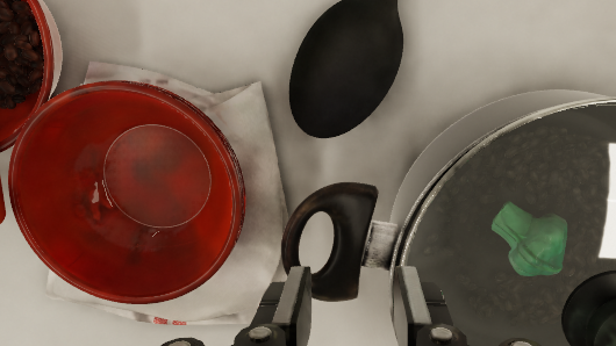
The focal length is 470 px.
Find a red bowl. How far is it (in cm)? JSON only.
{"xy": [155, 194], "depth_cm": 38.2}
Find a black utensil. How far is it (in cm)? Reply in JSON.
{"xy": [372, 41], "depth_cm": 36.7}
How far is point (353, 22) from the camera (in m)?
0.36
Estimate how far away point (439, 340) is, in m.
0.11
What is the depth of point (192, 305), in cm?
39.9
